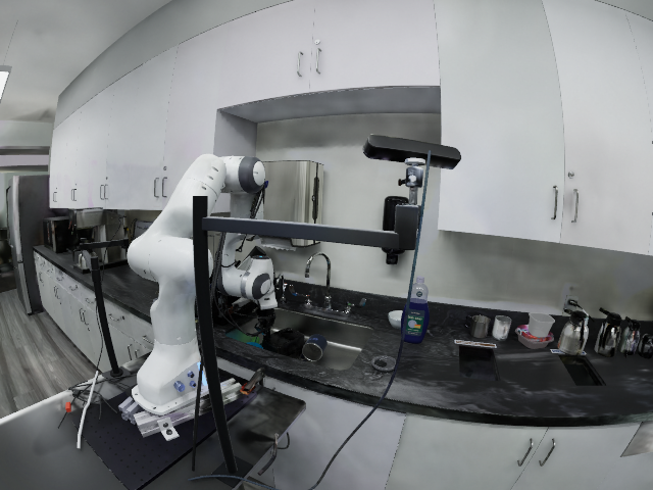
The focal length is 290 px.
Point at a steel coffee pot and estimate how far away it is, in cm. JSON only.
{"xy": [572, 341], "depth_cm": 83.5}
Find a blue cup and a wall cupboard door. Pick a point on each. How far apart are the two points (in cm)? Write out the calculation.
Blue cup: at (312, 346), depth ≈ 127.7 cm
Wall cupboard door: at (280, 39), depth ≈ 101.8 cm
Gap across the image ≈ 134.2 cm
Depth gap = 127.7 - 101.8 = 25.9 cm
Total distance = sqrt(gap across the image^2 + depth gap^2) = sqrt(134.2^2 + 25.9^2) = 136.7 cm
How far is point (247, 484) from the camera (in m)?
1.113
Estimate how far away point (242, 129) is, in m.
1.377
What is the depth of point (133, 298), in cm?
131.7
